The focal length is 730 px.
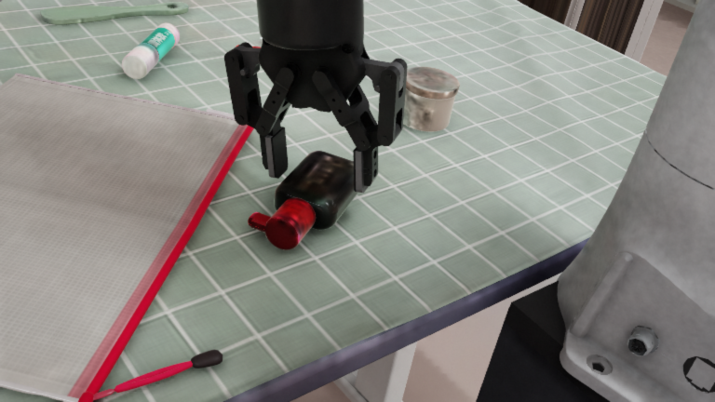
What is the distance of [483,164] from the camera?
2.279ft

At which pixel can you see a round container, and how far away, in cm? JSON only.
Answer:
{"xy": [419, 113], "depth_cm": 72.0}

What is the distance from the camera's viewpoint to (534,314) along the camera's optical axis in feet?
1.65

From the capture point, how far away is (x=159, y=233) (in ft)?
1.77

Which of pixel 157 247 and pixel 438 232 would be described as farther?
pixel 438 232

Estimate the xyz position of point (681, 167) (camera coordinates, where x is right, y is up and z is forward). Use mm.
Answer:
(184, 19, 415)

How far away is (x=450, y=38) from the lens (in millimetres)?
945

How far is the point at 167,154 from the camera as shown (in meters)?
0.63

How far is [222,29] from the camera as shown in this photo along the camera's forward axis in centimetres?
86.7

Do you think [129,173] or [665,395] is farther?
[129,173]

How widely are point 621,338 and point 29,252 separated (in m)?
0.40

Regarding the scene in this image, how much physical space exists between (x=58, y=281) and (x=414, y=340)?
0.806ft

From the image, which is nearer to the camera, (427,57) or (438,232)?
(438,232)

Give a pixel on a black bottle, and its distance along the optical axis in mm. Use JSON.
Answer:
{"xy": [325, 190], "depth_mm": 571}

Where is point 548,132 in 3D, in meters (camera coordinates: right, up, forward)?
(0.200, 0.072, 0.767)

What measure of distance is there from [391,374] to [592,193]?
668mm

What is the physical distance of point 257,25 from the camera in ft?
2.92

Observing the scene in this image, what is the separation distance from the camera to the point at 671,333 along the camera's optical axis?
0.44 m

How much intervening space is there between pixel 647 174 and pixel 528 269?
6.27 inches
